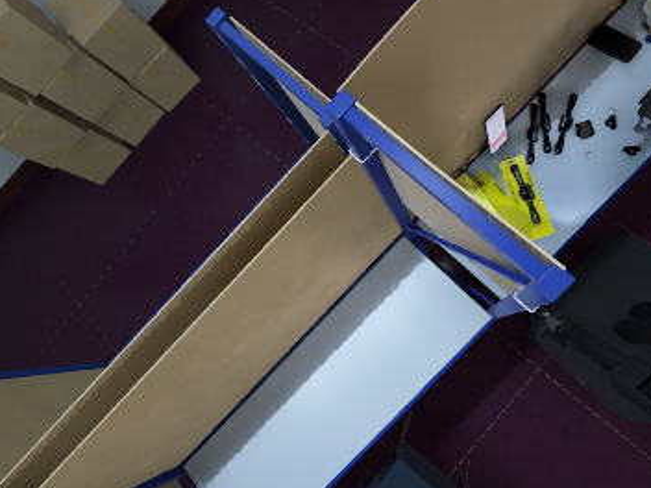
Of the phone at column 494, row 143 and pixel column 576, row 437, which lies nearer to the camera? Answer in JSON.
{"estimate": "phone at column 494, row 143"}
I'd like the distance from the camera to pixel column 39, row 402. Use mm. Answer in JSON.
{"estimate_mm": 1163}
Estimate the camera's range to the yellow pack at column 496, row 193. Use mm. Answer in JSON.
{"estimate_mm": 1076}
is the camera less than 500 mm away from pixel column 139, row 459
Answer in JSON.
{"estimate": false}
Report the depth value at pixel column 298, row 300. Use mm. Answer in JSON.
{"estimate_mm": 979}
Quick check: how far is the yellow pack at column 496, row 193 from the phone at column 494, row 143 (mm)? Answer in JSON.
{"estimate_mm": 155}
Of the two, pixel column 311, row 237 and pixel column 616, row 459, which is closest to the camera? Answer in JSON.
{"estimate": "pixel column 311, row 237"}
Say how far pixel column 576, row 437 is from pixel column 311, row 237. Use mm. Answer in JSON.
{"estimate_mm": 1617}
